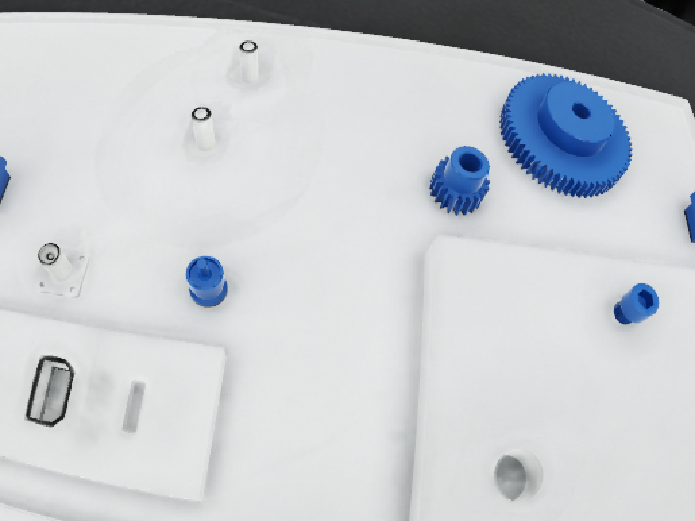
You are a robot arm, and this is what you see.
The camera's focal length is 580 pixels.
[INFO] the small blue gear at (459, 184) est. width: 2.2 cm
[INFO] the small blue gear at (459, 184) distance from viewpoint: 20.6 cm
